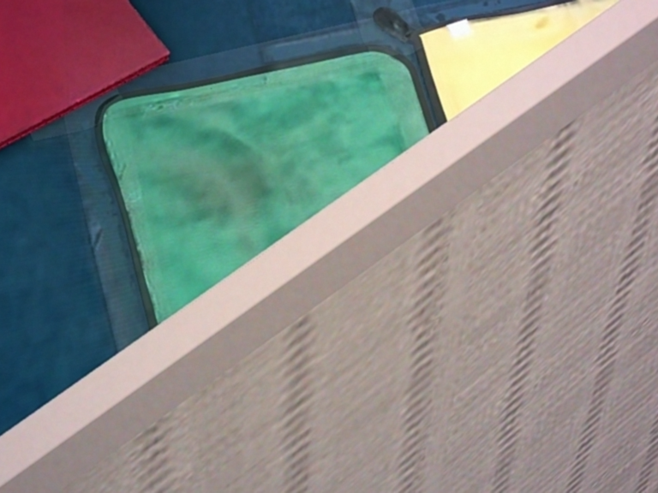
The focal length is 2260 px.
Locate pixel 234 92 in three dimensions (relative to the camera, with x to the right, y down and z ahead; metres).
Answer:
(-0.083, -0.135, 1.982)

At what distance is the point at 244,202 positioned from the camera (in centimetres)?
192.4

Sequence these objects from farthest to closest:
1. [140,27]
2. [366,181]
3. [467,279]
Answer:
1. [140,27]
2. [467,279]
3. [366,181]

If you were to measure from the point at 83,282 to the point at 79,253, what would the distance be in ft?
0.094

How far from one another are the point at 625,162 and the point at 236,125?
104.2 centimetres

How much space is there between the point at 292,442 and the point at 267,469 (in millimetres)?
15

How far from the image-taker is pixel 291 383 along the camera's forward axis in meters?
0.859

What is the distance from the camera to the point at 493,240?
900 mm

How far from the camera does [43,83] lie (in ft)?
6.475

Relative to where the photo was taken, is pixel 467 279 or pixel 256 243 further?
pixel 256 243

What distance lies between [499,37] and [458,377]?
3.492 feet

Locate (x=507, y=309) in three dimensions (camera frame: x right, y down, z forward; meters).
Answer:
(0.076, 0.027, 0.969)

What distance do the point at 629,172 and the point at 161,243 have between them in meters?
0.984

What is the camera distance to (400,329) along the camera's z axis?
0.897 meters

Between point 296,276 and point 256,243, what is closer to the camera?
point 296,276

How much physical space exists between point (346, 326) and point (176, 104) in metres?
1.138

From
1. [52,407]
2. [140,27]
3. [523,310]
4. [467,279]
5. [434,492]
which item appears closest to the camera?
[52,407]

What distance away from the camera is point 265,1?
2.039m

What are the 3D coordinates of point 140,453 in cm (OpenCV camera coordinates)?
(-6.7, 7.4, 81.1)

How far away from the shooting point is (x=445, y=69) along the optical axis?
78.68 inches

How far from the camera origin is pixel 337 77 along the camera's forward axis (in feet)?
6.539

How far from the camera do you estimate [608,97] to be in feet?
2.881

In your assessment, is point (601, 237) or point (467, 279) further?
point (601, 237)
